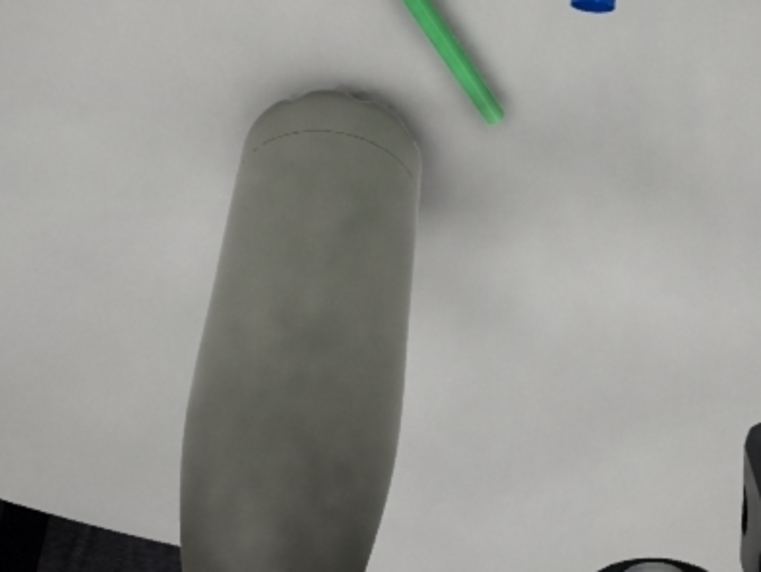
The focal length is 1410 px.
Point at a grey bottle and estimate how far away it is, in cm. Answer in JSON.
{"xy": [291, 326], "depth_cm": 44.8}
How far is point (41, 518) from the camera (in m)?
0.970
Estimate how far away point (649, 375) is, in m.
0.663
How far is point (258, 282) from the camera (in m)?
0.464
